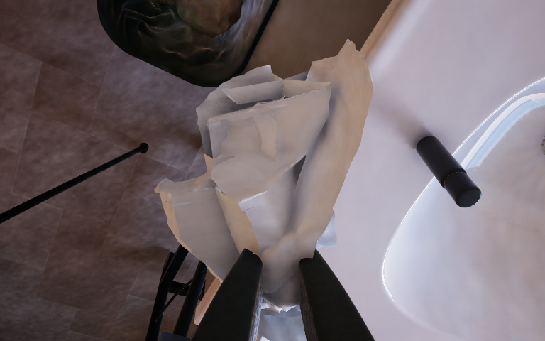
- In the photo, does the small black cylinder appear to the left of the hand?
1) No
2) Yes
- 1
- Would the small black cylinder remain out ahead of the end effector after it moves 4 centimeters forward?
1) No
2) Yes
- 2
